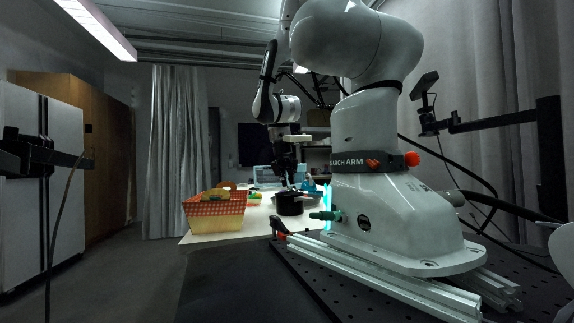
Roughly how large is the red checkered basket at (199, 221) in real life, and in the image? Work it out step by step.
True size ≈ 16.8 cm
Opposite edges: (184, 210), (246, 205)
Size in pixels = √((246 − 184)² + (210 − 205)²) = 62 px
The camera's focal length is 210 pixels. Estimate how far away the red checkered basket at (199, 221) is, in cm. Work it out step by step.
Distance from the camera = focal length × true size ÷ size in pixels = 210 × 16.8 ÷ 62 = 56.9 cm
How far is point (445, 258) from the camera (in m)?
0.23
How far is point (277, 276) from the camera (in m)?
0.32
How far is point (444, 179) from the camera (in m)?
1.35
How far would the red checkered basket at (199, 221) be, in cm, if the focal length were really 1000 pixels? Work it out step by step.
Distance from the camera = focal length × true size ÷ size in pixels = 1000 × 16.8 ÷ 62 = 271.0 cm
